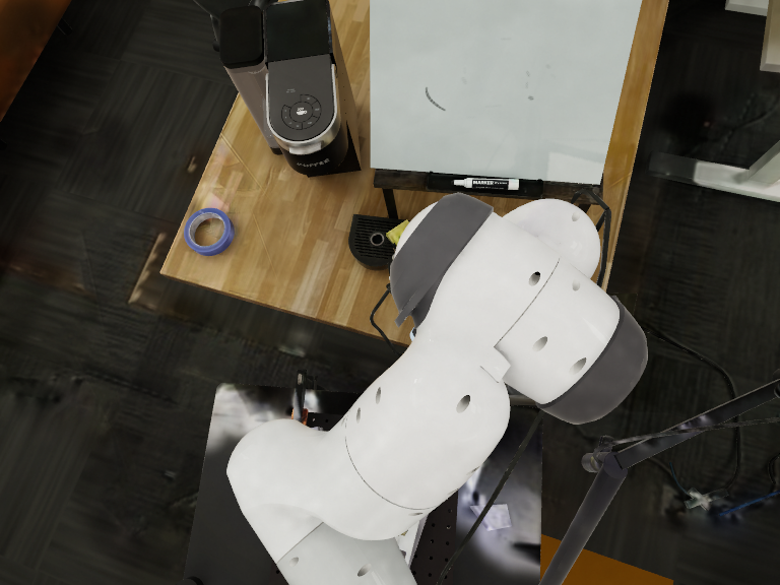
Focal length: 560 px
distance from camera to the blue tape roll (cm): 121
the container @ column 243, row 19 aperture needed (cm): 8
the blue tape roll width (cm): 10
